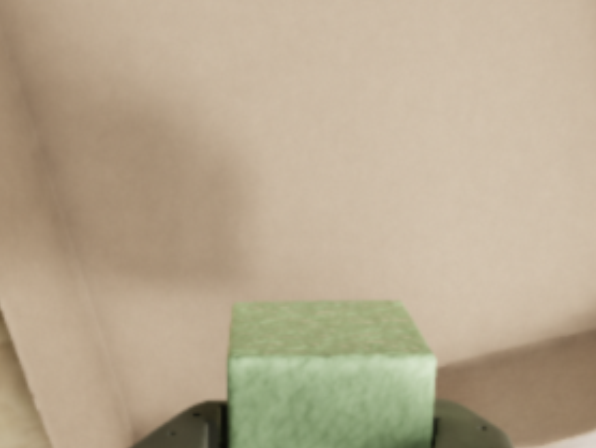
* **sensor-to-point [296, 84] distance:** 20.6 centimeters
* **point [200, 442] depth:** 12.7 centimeters
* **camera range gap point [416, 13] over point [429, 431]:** 6.9 centimeters
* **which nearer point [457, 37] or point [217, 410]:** Point [217, 410]
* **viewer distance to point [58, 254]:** 20.7 centimeters
